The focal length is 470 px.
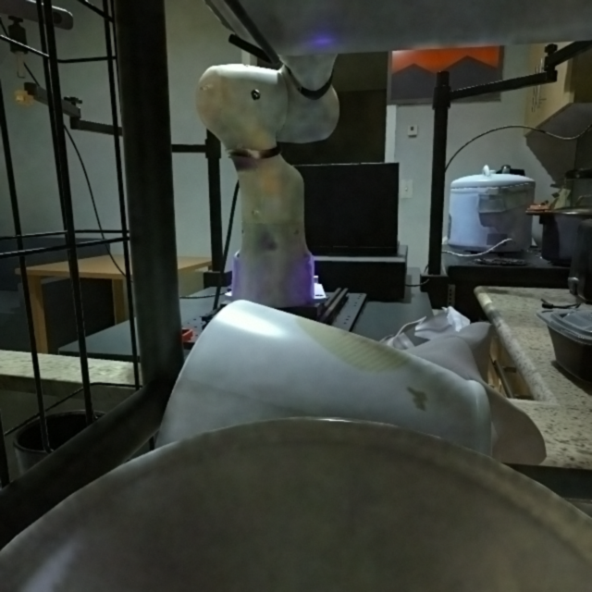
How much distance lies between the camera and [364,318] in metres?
0.946

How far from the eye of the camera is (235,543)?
2.85 inches

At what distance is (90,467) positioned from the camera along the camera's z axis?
114 mm

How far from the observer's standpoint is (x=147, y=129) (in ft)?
0.483

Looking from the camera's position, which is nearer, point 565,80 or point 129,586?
point 129,586

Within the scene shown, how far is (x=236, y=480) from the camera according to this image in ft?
0.279

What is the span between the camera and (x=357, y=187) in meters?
1.229

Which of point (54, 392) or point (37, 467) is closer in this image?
point (37, 467)

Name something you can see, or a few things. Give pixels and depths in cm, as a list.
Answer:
- rice cooker (485, 200): 148.3 cm
- black dish rack (134, 43): 14.2 cm

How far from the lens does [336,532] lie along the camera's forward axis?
0.073m

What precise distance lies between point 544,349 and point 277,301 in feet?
1.364

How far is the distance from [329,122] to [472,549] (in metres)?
0.812

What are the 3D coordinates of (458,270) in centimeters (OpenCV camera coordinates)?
(43.8, -6.9, 127.0)

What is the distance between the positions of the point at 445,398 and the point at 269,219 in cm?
64.9

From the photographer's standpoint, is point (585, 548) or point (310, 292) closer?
point (585, 548)

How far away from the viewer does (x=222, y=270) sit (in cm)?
90.1

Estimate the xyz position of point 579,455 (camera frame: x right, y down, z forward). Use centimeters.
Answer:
(24.2, 13.6, 40.3)

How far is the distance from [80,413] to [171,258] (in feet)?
1.298
